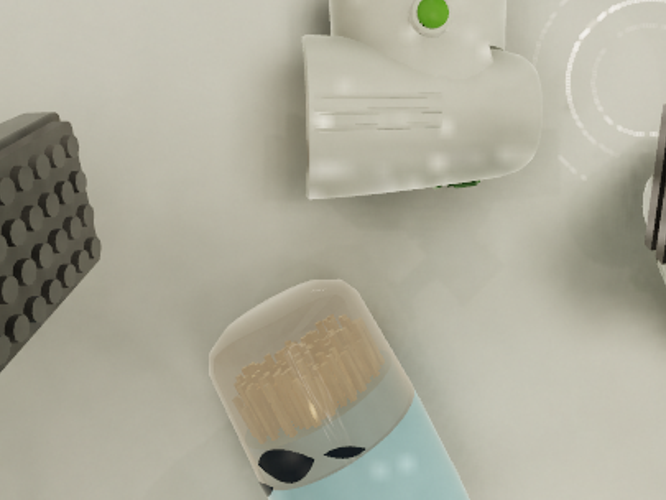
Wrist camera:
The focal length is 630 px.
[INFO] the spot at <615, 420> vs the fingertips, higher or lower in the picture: lower
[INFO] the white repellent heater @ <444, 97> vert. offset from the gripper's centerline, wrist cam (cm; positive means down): -0.2
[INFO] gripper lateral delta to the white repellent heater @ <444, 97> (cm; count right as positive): 1.4
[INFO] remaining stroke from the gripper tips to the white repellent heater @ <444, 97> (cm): 3.0
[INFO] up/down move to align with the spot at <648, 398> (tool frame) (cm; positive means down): 9.2
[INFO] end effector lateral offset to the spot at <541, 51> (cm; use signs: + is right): 4.5
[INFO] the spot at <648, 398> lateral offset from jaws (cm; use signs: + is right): 7.8
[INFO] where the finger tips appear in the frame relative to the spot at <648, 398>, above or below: above
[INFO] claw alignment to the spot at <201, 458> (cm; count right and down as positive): (-5.4, 11.2)
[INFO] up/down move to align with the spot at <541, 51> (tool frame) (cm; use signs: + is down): -0.4
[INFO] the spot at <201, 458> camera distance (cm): 18.8
